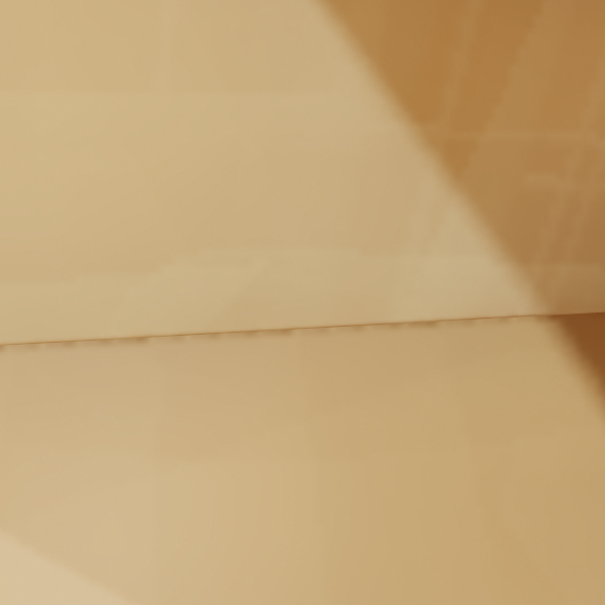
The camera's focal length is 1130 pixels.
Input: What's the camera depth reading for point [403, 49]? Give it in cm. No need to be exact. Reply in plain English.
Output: The depth of point [403, 49] is 28 centimetres.
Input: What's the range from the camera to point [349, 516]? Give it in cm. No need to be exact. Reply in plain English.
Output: From where the picture was taken, point [349, 516] is about 27 centimetres away.
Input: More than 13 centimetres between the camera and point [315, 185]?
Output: yep
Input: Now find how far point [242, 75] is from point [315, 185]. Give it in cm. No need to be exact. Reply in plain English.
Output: The straight-line distance between point [315, 185] and point [242, 75] is 4 centimetres.
